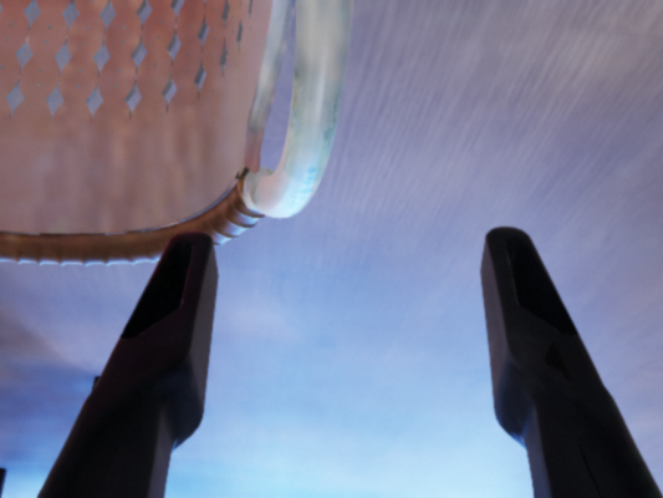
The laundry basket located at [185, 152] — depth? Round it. 27 cm
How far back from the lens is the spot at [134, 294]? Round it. 73 cm
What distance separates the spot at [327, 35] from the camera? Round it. 15 cm
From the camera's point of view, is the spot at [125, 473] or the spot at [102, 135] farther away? The spot at [102, 135]
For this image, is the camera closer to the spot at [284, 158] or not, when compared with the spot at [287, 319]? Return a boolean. True
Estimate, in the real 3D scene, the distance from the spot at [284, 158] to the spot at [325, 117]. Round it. 2 cm
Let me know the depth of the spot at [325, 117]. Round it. 16 cm
